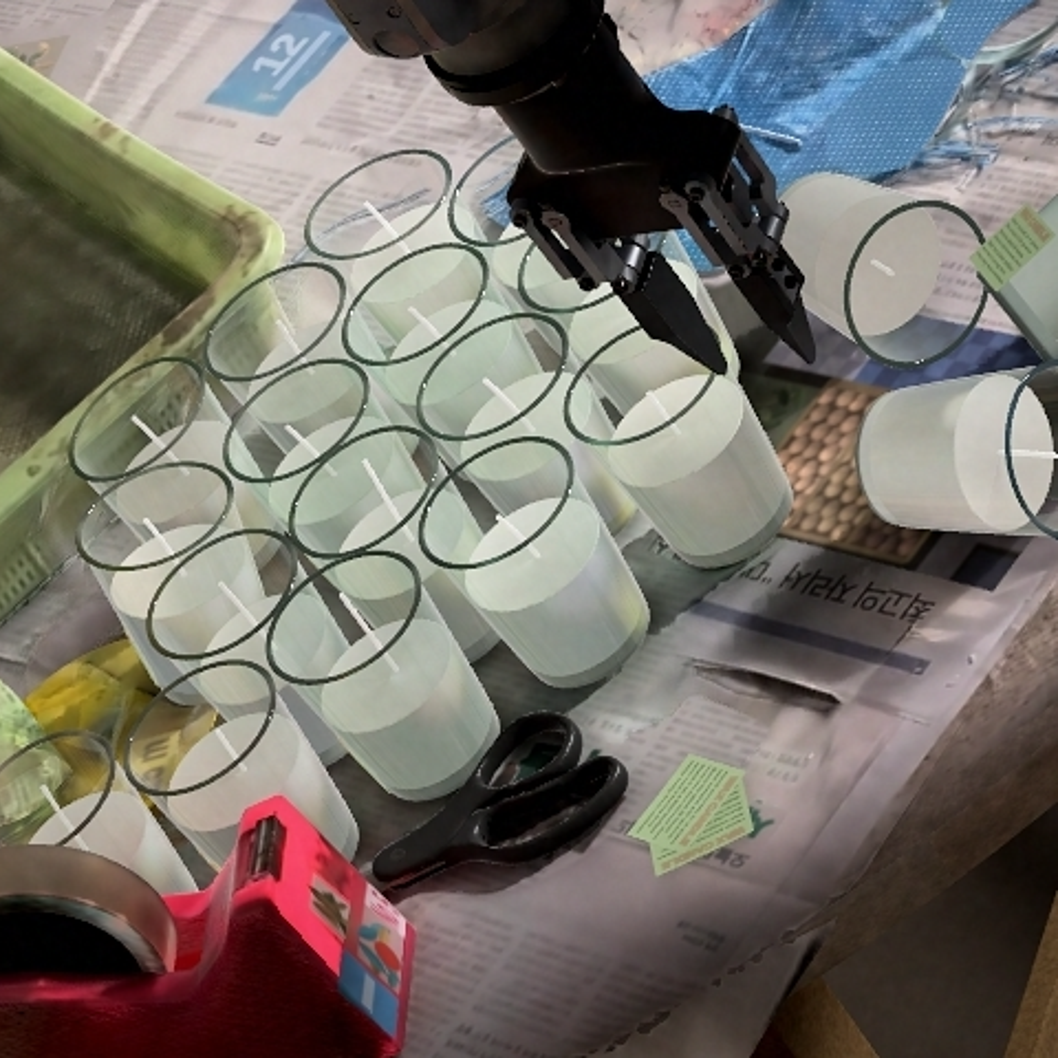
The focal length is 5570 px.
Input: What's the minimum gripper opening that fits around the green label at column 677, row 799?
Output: 0.04 meters
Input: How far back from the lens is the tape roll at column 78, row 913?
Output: 2.12 meters
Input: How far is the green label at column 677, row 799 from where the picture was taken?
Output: 2.15 meters
